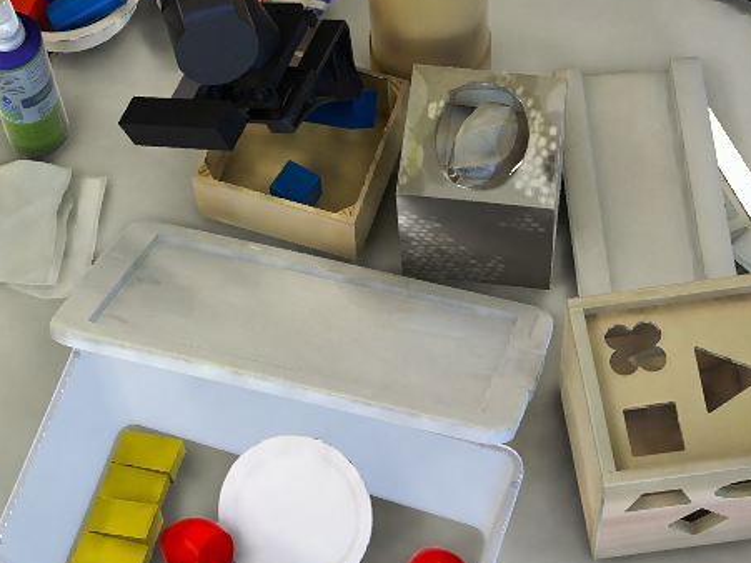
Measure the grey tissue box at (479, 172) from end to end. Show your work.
Physical span: about 16.4 cm
Edges: (469, 281), (490, 71)
Apparent span = sqrt((490 - 469)^2 + (281 - 71)^2) = 211 px
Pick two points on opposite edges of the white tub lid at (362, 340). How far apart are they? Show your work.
Physical span: about 33.8 cm
Edges: (82, 276), (537, 381)
Apparent span = sqrt((537 - 82)^2 + (381 - 276)^2) = 467 px
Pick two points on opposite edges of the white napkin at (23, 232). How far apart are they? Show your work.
Physical span: about 10.3 cm
Edges: (13, 288), (38, 161)
Apparent span = sqrt((38 - 13)^2 + (288 - 161)^2) = 129 px
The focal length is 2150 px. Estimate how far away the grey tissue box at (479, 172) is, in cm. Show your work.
Depth = focal length * physical span / apparent span = 2150 * 16.4 / 211 = 167.1 cm
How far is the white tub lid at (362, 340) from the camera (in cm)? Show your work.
Depth = focal length * physical span / apparent span = 2150 * 33.8 / 467 = 155.6 cm
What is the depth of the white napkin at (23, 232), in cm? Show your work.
Depth = focal length * physical span / apparent span = 2150 * 10.3 / 129 = 171.7 cm
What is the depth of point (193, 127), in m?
1.49
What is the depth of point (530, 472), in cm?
156.0
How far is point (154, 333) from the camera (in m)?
1.51
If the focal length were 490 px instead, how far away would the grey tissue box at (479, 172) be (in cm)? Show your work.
Depth = focal length * physical span / apparent span = 490 * 16.4 / 211 = 38.1 cm
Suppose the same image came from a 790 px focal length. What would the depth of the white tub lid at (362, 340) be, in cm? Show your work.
Depth = focal length * physical span / apparent span = 790 * 33.8 / 467 = 57.2 cm
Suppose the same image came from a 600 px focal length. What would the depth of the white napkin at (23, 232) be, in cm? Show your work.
Depth = focal length * physical span / apparent span = 600 * 10.3 / 129 = 47.9 cm
